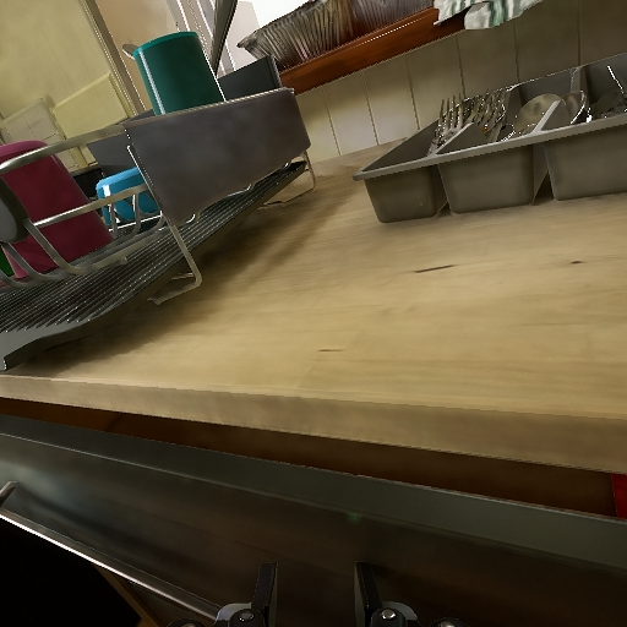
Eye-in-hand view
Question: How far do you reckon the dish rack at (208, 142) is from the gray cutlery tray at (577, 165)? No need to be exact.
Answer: 25 cm

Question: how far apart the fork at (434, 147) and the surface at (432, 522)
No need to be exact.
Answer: 31 cm

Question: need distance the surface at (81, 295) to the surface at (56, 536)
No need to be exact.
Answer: 18 cm

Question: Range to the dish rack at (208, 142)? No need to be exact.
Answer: 32 cm

